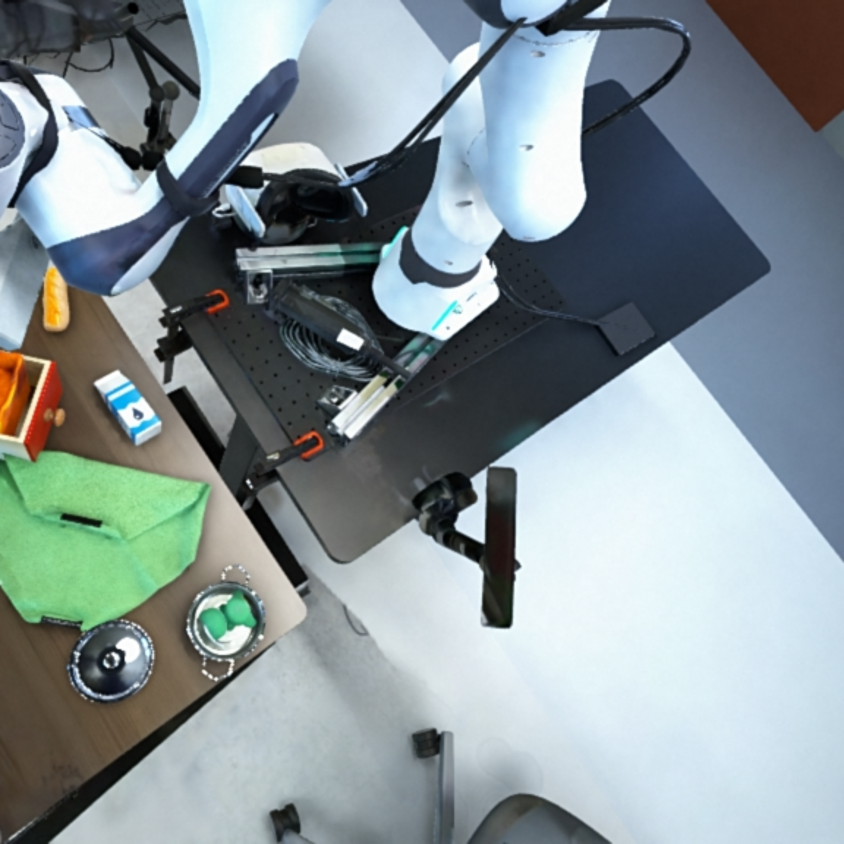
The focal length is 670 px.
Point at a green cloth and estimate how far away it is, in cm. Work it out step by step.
Pixel: (38, 542)
Edges: (55, 625), (90, 460)
Apparent size = √((90 - 55)² + (625 - 460)²) = 169 px
Actual size ≈ 21.4 cm
Depth = focal length × actual size / apparent size = 670 × 21.4 / 169 = 84.8 cm
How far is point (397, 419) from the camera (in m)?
1.054
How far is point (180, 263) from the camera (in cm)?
104.2
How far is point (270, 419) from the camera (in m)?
0.990
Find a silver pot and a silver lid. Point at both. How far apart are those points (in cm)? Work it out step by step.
Silver pot: pixel (245, 636), depth ≈ 88.8 cm
Silver lid: pixel (109, 658), depth ≈ 81.9 cm
Difference across the image ≈ 15.5 cm
Depth difference = 88.8 - 81.9 = 6.9 cm
Total distance = √(difference across the image² + depth difference²) = √(15.5² + 6.9²) = 17.0 cm
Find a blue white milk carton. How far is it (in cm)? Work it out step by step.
Pixel: (120, 406)
Edges: (107, 376), (151, 438)
Apparent size = √((151 - 107)² + (438 - 376)²) = 76 px
Actual size ≈ 10.7 cm
Depth = focal length × actual size / apparent size = 670 × 10.7 / 76 = 94.3 cm
